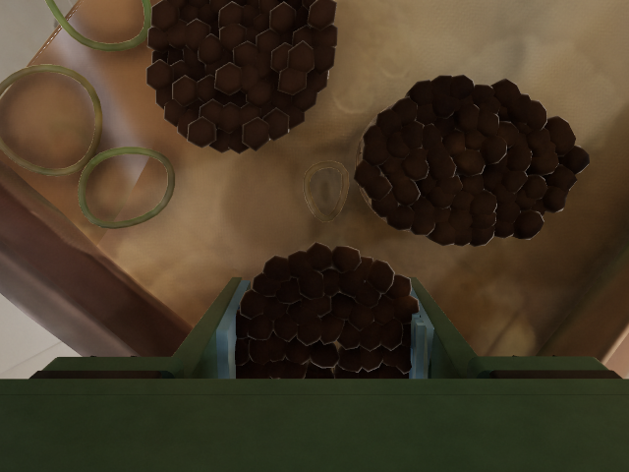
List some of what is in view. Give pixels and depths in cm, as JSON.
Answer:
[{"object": "olive rubber band", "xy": [53, 70], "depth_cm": 20.2}, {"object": "small brown rubber band", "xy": [335, 212], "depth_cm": 21.2}, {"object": "green rubber band", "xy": [97, 46], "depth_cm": 20.0}]

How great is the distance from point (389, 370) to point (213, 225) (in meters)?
0.098

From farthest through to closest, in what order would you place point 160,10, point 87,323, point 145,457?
point 87,323 > point 160,10 > point 145,457

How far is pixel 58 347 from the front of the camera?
40.21 inches

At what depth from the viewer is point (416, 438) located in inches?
2.93

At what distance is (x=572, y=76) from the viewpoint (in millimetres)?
204

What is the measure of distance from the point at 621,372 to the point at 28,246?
0.214 metres

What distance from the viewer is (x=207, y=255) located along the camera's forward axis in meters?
0.221

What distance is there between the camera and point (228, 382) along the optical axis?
9.1 centimetres

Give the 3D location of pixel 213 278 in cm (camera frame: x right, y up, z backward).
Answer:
(-4.1, -1.7, -22.3)

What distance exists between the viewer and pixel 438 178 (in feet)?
0.516

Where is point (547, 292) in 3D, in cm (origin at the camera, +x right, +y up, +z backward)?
(9.5, -2.3, -22.1)

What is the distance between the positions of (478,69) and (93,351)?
0.561 feet

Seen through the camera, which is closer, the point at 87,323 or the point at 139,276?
the point at 87,323

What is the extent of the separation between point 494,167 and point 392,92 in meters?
0.064

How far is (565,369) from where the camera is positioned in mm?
100

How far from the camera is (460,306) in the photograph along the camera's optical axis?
0.223 m

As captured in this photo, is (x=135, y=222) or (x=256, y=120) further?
(x=135, y=222)
